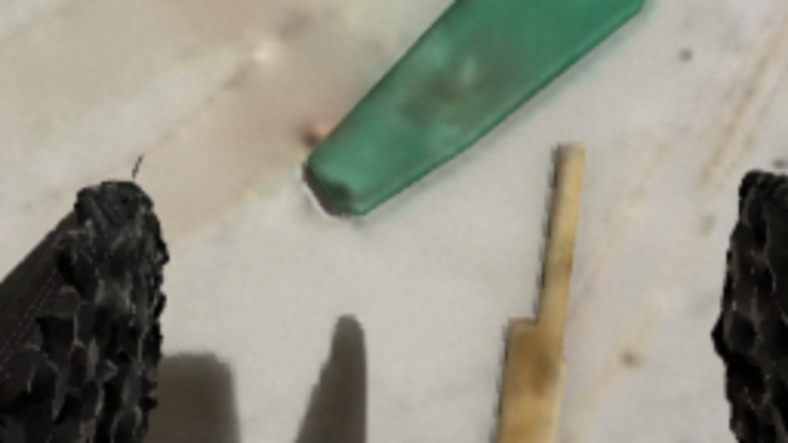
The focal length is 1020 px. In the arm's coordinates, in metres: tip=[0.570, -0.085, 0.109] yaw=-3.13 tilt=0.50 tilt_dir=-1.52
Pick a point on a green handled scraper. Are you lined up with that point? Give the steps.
Green handled scraper: pixel (463, 59)
Spot straight below the gripper: (411, 17)
Gap right in the picture ≈ 0.011 m
Gap up in the picture ≈ -0.008 m
Picture right, in the arm's axes = (cos(yaw), sin(yaw)) = (cos(-3.13), sin(-3.13)) = (-1.000, -0.012)
Picture up, in the arm's axes = (-sin(yaw), cos(yaw)) = (0.012, -1.000)
Move = gap right × picture right + gap up × picture up = 0.011 × (-1.000, -0.012) + (-0.008) × (0.012, -1.000) = (-0.011, 0.008) m
New position = tip + move = (0.570, -0.085) + (-0.011, 0.008) = (0.559, -0.077) m
Distance to move = √((-0.011)² + 0.008²) = 0.014 m
Lined up (within 0.02 m)? 0.014 < 0.02, so yes
